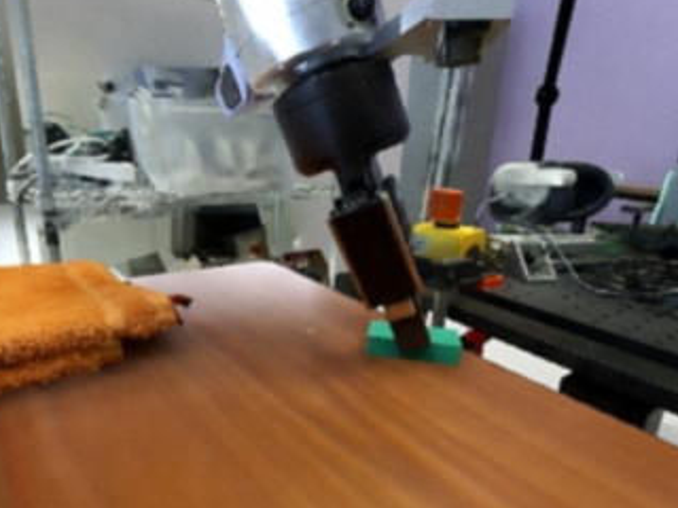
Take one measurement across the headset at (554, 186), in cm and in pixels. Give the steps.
True size ≈ 8.1 cm
Endpoints: (553, 223), (556, 160)
Size in the image = sqrt((556 - 553)^2 + (223 - 160)^2) = 63 px
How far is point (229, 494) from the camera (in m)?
0.19
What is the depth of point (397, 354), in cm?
30.9
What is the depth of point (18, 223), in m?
1.30
